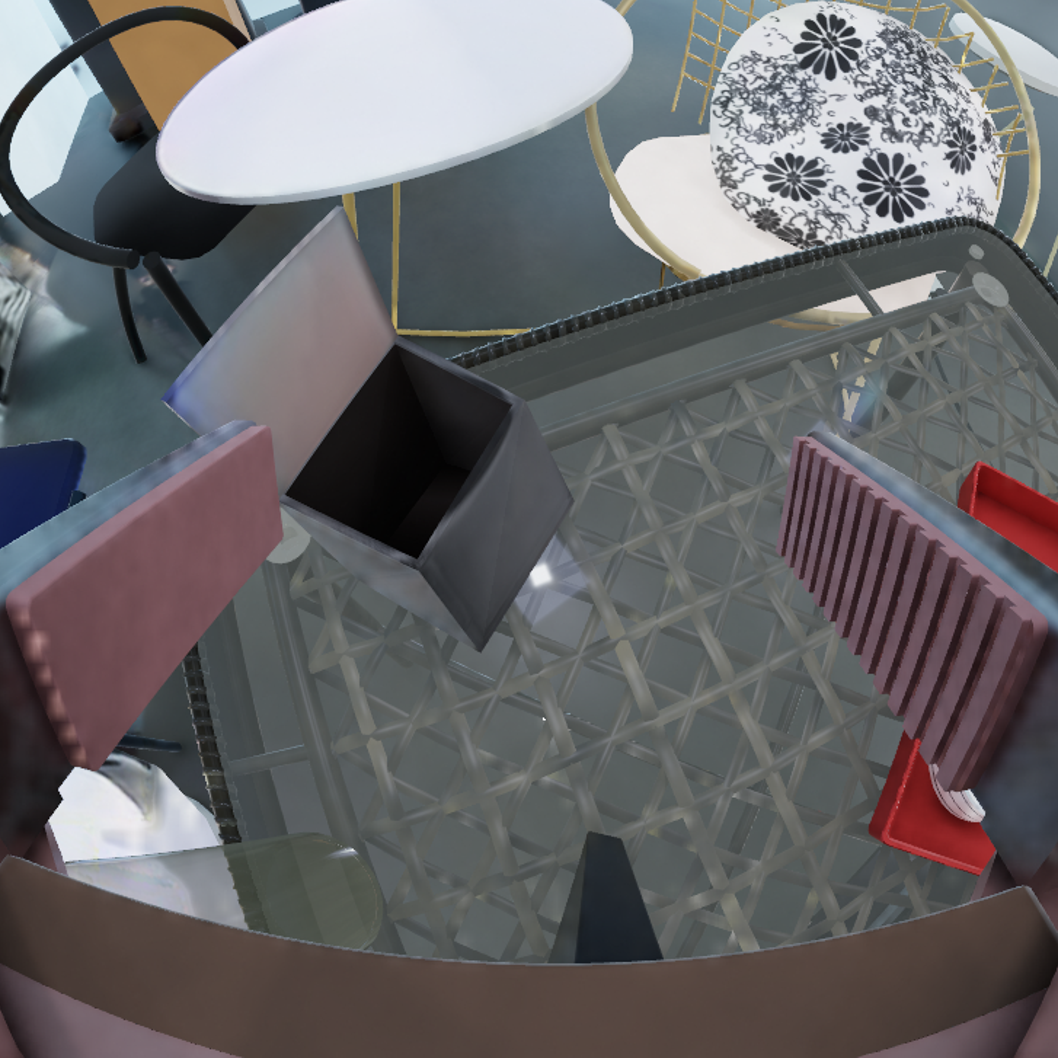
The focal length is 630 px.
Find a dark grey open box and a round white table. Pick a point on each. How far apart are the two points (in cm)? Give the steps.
Dark grey open box: at (427, 431), depth ≈ 28.3 cm
Round white table: at (435, 66), depth ≈ 49.4 cm
Offset in the image plane ≈ 37.6 cm
Depth offset = 49.4 - 28.3 = 21.1 cm
Total distance = √(offset in the image plane² + depth offset²) = √(37.6² + 21.1²) = 43.1 cm
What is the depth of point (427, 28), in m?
0.545
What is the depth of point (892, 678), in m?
0.060
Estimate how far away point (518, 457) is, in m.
0.229
